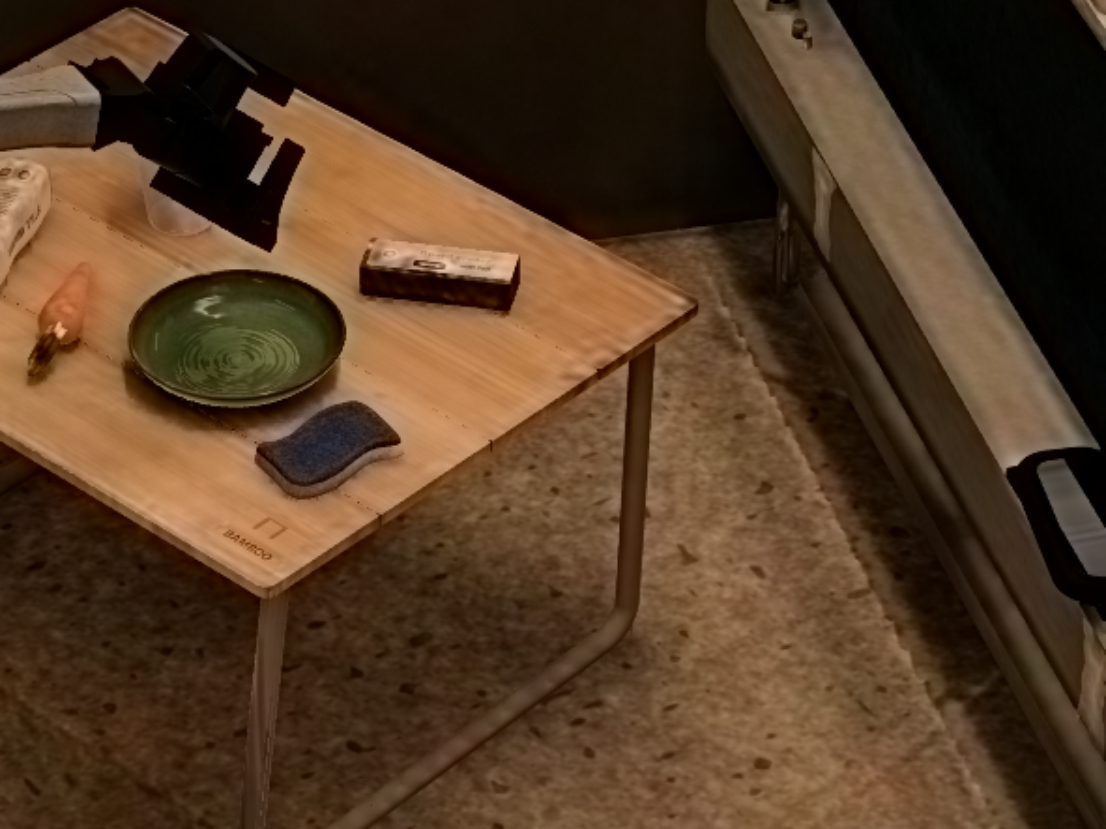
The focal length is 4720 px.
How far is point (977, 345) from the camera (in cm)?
444.0
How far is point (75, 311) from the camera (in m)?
4.429
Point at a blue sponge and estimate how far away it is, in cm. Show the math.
Position in the image: (356, 438)
Opposite edges: (271, 477), (385, 421)
Size in pixels = √((385 − 271)² + (477 − 421)²) = 127 px
Real size ≈ 12.0 cm
Distance from the camera = focal length × real size / size in pixels = 4720 × 12.0 / 127 = 446.0 cm
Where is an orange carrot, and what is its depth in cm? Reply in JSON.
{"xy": [68, 302], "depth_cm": 443.4}
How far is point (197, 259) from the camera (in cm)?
455.8
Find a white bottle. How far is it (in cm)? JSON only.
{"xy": [12, 201], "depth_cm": 454.8}
